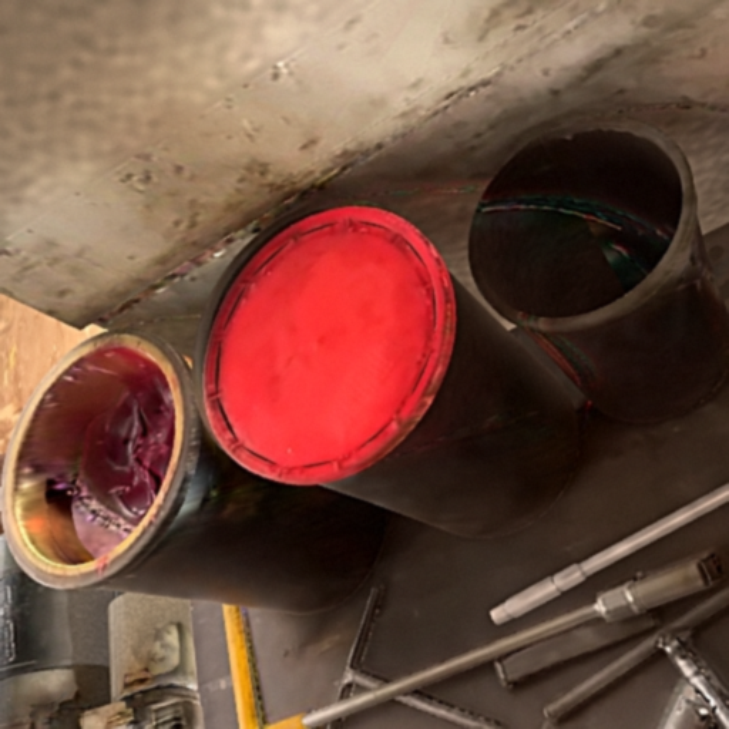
Q: Is the black open container at <598, 306> set back farther from the camera than point <234, 376>?
A: Yes
Q: Is the red lid at <346, 360> set back farther from the camera than point <262, 585>?
A: No
Q: Is point <383, 481> set back farther from the camera than point <53, 507>?
A: No
Q: Is point <123, 659> set back farther from the camera than point <54, 547>?
A: Yes
Q: Does the gap between the lens and point <322, 598> exceed 200 mm?
A: Yes
